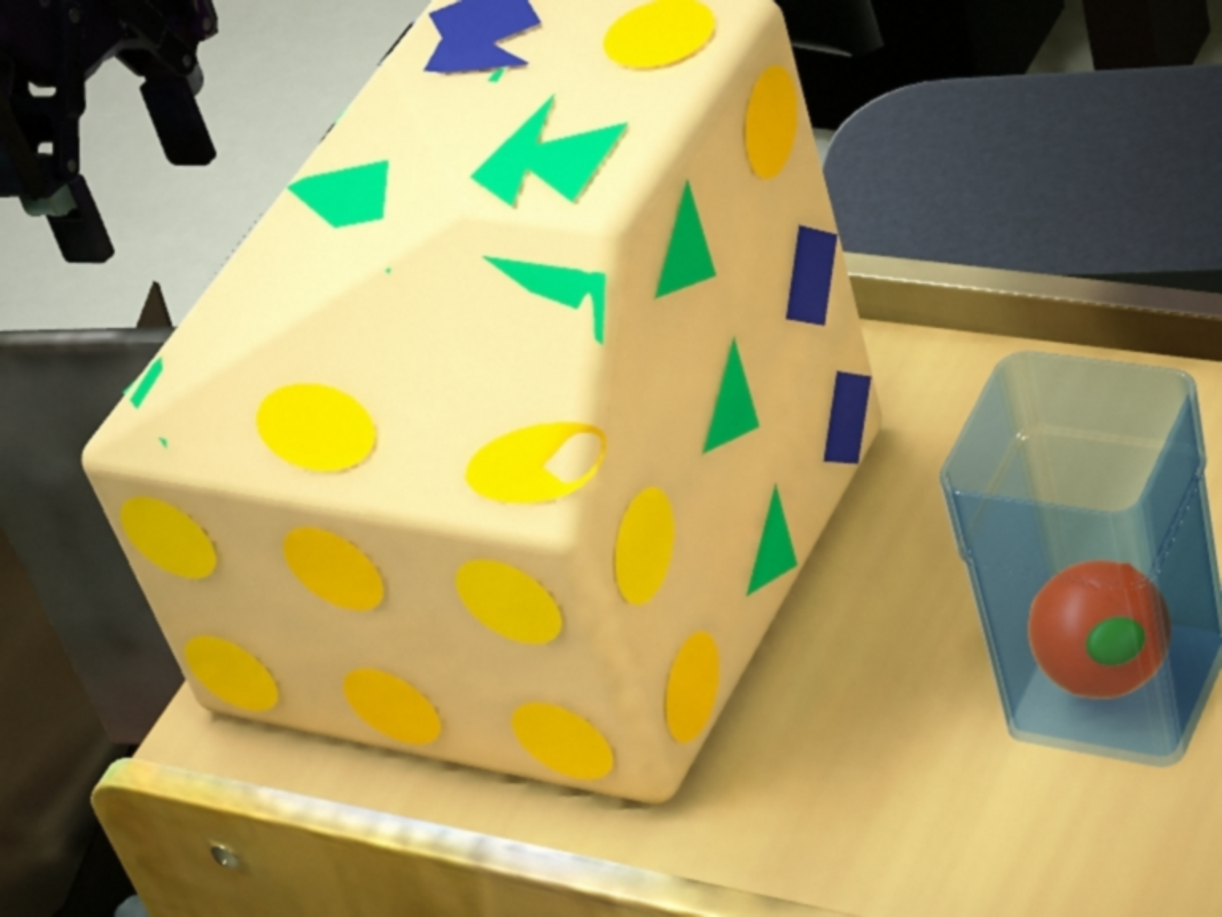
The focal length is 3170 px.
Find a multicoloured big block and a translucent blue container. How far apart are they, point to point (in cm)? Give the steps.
Multicoloured big block: at (502, 479), depth ≈ 89.1 cm
Translucent blue container: at (1085, 651), depth ≈ 90.1 cm
Difference across the image ≈ 17.3 cm
Depth difference = 90.1 - 89.1 = 1.0 cm
Straight-line distance = √(difference across the image² + depth difference²) = √(17.3² + 1.0²) = 17.3 cm
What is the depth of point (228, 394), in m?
0.940
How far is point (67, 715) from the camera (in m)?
1.750
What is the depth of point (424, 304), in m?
0.907
